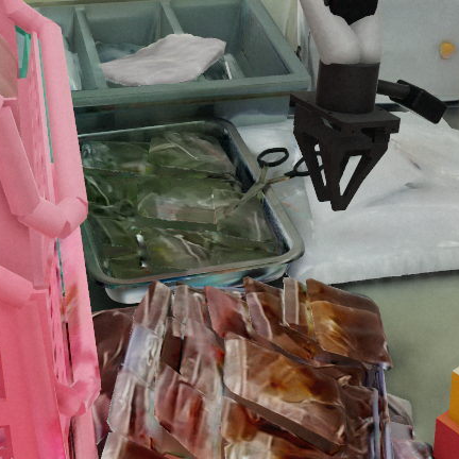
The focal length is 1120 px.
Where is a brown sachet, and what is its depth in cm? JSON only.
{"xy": [291, 379], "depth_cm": 92.6}
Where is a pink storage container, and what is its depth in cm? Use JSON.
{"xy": [1, 310], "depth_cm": 61.6}
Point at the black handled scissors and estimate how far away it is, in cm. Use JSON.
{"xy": [264, 167], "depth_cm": 122.9}
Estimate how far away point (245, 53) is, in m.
1.542
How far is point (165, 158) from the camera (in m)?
1.231
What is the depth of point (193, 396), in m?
0.913
